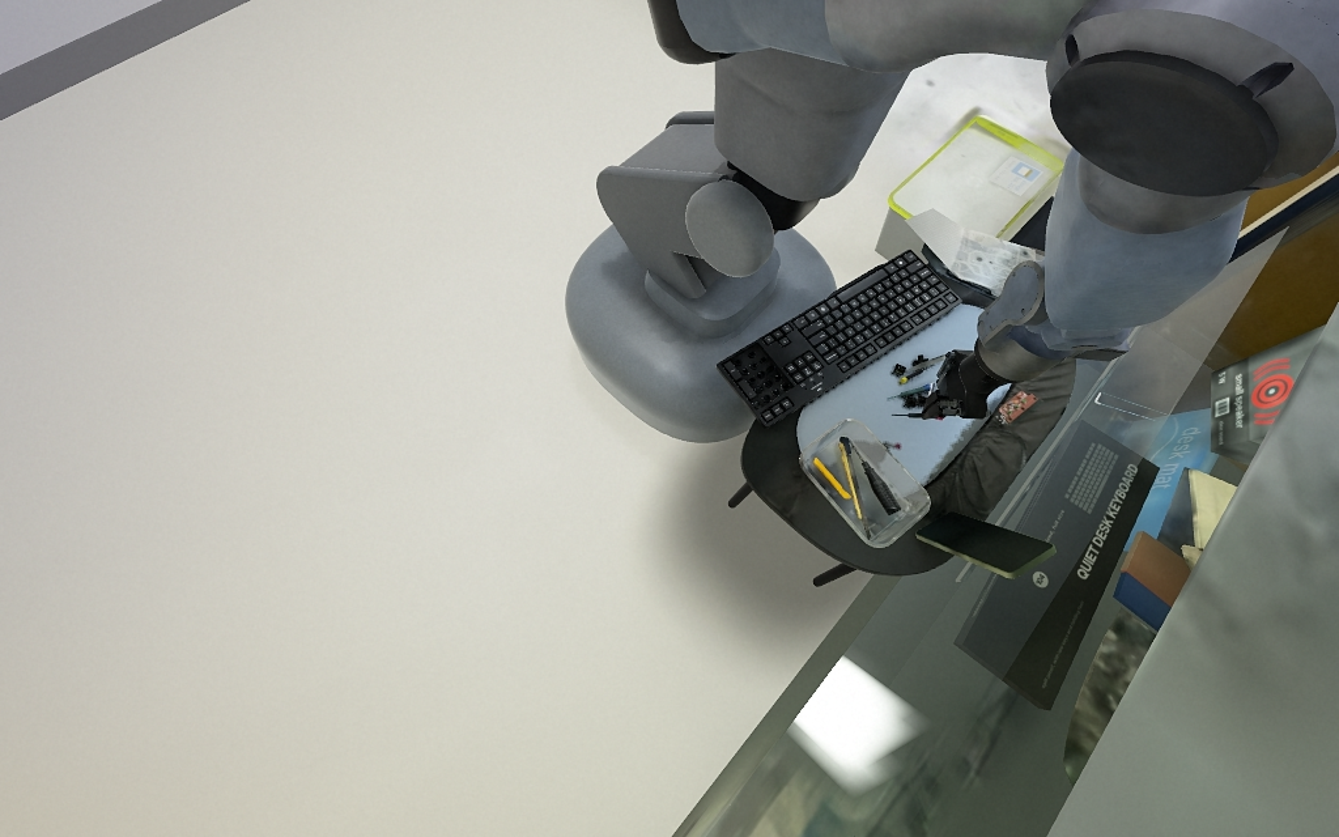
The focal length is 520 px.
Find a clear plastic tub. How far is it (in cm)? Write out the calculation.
Location: (887, 532)
Opposite edges: (823, 433), (907, 530)
Apparent span = sqrt((907 - 823)^2 + (530 - 433)^2) = 128 px
True span ≈ 17.3 cm
Depth = focal length * true span / apparent span = 520 * 17.3 / 128 = 70.3 cm
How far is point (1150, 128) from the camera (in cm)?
17.2
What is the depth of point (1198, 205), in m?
0.228
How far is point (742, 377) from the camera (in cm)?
82.4
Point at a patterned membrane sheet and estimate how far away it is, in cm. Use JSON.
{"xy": [997, 259], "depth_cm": 91.8}
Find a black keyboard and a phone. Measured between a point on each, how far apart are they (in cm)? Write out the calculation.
Black keyboard: at (766, 366), depth ≈ 83.5 cm
Phone: at (976, 544), depth ≈ 66.4 cm
Difference across the image ≈ 34.0 cm
Depth difference = 83.5 - 66.4 = 17.1 cm
Straight-line distance = sqrt(difference across the image^2 + depth difference^2) = sqrt(34.0^2 + 17.1^2) = 38.1 cm
